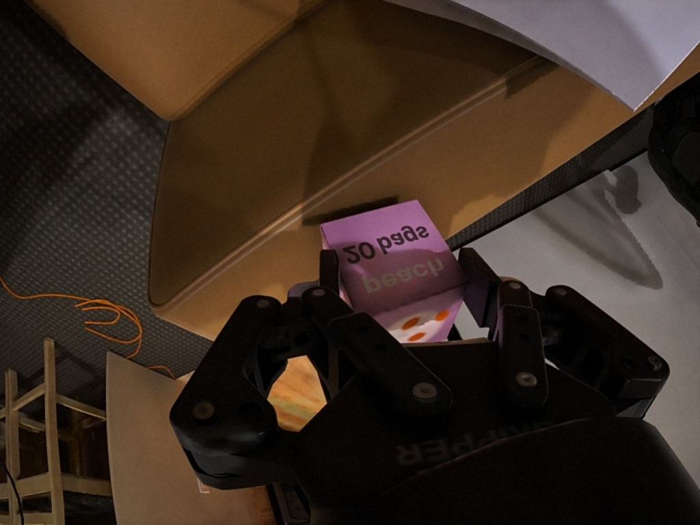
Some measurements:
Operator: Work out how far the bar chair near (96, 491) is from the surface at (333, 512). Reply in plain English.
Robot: The bar chair near (96, 491) and the surface at (333, 512) sit about 1.549 meters from each other.
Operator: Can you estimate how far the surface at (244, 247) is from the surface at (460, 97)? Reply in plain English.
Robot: The real-world distance between the surface at (460, 97) and the surface at (244, 247) is approximately 0.143 meters.
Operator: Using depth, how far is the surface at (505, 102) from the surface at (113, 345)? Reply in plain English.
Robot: Taking depth into account, the surface at (505, 102) and the surface at (113, 345) are 1.615 meters apart.
